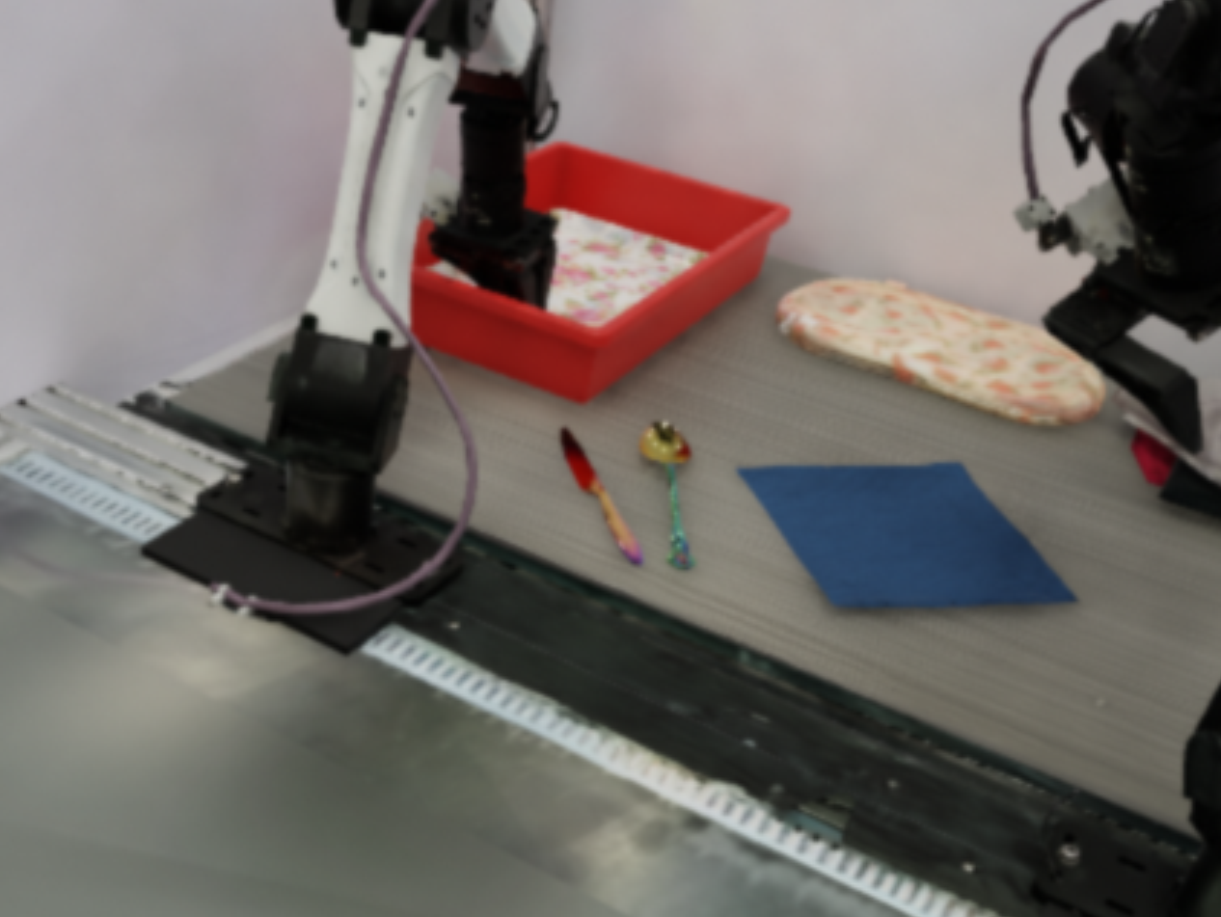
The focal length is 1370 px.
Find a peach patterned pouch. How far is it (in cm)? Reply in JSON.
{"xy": [930, 345], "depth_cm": 131.6}
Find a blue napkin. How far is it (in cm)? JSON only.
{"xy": [941, 525], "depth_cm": 109.0}
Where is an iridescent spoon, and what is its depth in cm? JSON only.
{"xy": [652, 444], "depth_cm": 115.1}
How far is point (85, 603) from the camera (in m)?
0.903
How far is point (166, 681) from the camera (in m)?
0.846
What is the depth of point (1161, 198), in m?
0.789
